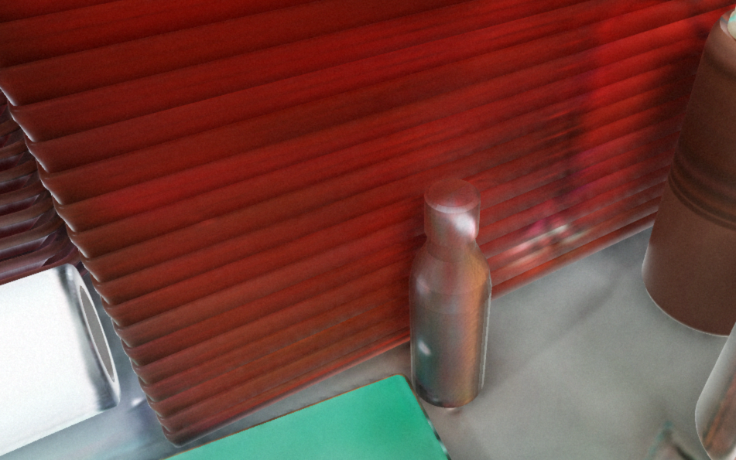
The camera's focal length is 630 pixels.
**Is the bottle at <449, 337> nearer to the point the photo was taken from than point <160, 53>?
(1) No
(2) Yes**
(1)

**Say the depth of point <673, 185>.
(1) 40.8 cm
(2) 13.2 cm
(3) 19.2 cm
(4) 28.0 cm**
(4)

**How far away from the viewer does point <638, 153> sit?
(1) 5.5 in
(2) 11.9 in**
(2)

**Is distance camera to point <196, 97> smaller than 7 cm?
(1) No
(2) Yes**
(1)

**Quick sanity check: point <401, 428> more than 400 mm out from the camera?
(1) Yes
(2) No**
(2)

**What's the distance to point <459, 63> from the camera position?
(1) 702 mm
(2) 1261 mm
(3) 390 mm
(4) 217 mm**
(4)

